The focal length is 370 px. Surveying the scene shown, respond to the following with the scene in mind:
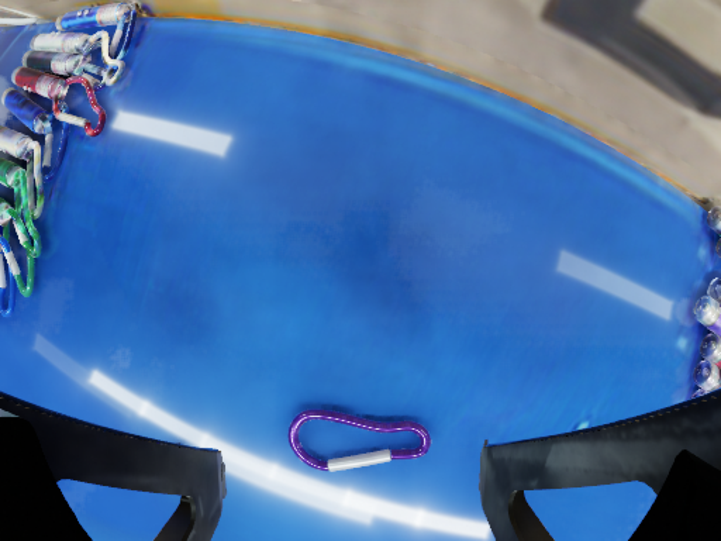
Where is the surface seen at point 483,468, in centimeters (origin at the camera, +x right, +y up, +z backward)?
(2.9, -4.7, -7.4)

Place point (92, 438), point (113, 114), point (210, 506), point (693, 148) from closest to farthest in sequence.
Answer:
point (92, 438), point (210, 506), point (693, 148), point (113, 114)

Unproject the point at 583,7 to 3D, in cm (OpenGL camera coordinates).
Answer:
(6.8, 8.0, -7.6)

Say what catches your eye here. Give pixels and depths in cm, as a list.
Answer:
- purple carabiner clip (399, 426): 11.1 cm

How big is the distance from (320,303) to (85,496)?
143 mm

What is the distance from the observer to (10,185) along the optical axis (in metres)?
0.121

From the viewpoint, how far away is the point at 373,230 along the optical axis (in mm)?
123

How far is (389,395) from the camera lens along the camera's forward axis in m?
0.116

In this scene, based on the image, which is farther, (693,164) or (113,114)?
(113,114)

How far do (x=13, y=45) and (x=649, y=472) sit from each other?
1.217 feet

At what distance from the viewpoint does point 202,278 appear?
0.399 feet

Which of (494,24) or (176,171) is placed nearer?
(494,24)

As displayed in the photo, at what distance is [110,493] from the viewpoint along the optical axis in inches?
4.31

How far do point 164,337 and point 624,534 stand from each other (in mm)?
214

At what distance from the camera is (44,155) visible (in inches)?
5.00

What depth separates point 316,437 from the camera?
11.4 centimetres

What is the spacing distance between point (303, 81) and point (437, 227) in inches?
3.11

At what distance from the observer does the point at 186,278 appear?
4.79 inches
